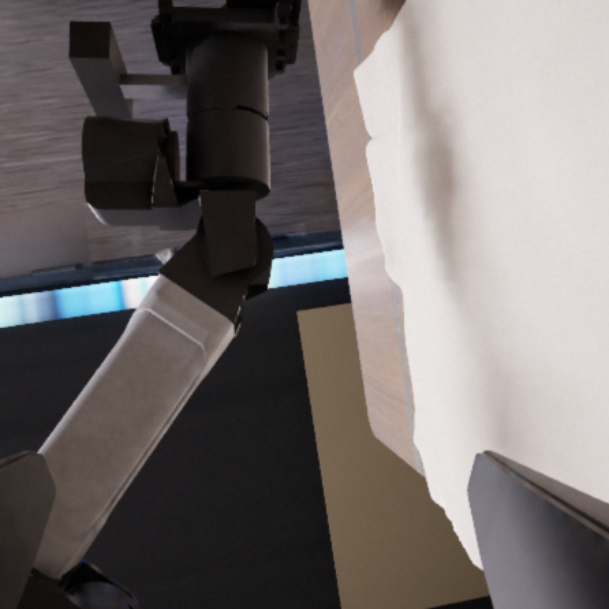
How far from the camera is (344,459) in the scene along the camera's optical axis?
2001mm

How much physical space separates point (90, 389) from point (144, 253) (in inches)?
65.22

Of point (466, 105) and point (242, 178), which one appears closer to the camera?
point (466, 105)

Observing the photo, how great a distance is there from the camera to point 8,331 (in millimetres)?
1929

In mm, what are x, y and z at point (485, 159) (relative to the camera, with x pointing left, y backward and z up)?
(-102, -389, 82)

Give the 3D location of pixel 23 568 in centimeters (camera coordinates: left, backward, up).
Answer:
(4.5, -11.1, -4.3)

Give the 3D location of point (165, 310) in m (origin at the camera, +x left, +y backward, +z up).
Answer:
(0.085, -0.423, -0.004)

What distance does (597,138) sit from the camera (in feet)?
0.883

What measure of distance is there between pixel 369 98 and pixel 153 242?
1496mm

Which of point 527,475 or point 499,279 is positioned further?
point 499,279

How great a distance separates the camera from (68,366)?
194.4 cm

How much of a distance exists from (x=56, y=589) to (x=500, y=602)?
0.339m

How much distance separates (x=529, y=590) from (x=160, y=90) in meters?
0.450

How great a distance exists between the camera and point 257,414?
78.14 inches

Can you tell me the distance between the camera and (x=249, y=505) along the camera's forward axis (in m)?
2.002

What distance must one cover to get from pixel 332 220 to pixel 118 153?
167.1cm

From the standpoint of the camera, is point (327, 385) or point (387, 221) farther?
point (327, 385)

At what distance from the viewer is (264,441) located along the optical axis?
2.013 meters

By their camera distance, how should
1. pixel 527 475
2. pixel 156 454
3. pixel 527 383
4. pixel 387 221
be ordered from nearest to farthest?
pixel 527 475, pixel 527 383, pixel 387 221, pixel 156 454

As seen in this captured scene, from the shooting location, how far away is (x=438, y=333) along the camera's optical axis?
528mm

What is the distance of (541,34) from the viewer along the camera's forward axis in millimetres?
302

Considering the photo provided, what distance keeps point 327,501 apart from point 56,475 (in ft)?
5.473

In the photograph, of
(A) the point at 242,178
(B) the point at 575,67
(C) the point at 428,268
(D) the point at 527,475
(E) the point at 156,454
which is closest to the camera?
(D) the point at 527,475
